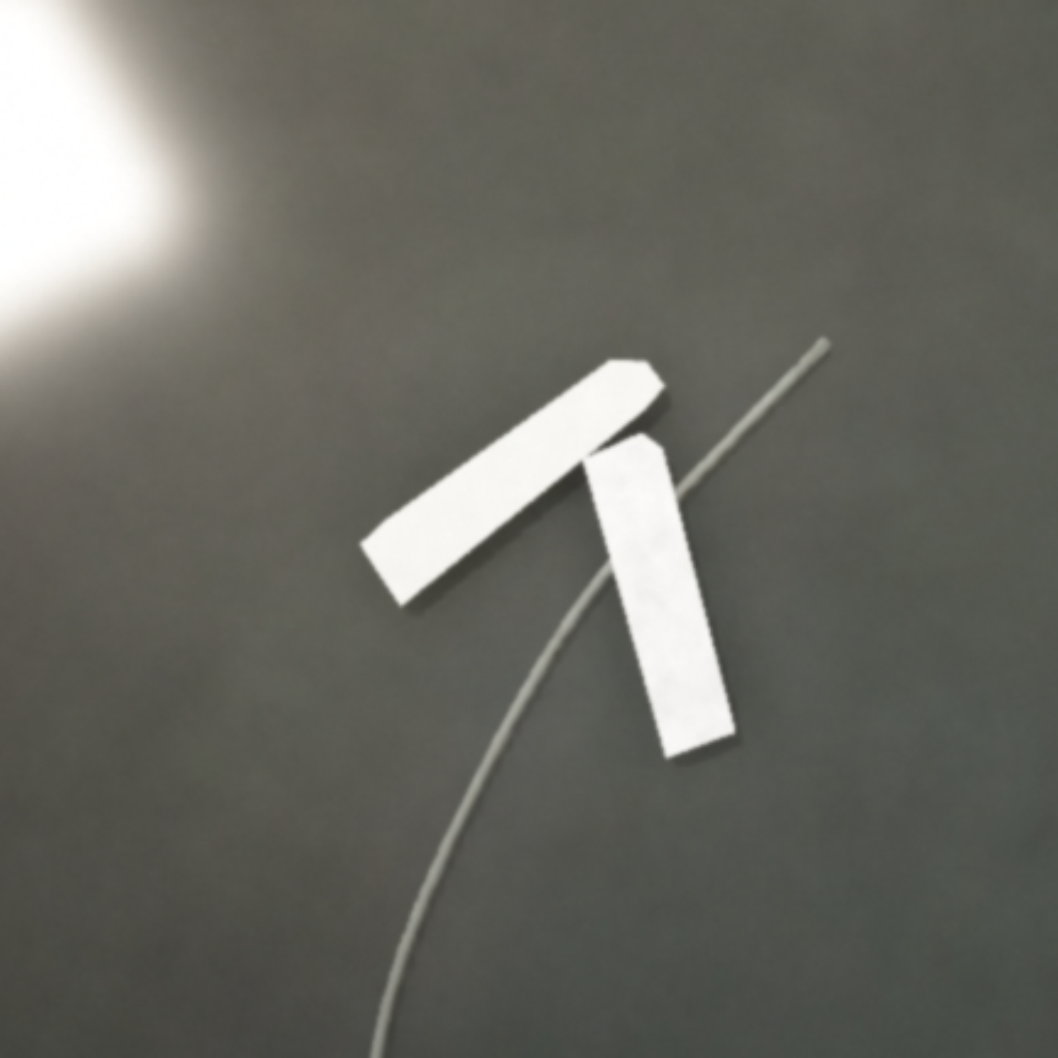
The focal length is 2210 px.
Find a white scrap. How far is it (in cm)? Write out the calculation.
Location: (601, 400)
Edge pixels: (379, 574), (644, 362)
Size in the image = sqrt((644 - 379)^2 + (574 - 362)^2) = 339 px
Real size: about 3.3 cm
Distance from the camera = focal length * real size / size in the image = 2210 * 3.3 / 339 = 21.5 cm
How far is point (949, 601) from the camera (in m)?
0.212
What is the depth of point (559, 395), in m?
0.217
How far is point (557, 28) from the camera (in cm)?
22.3
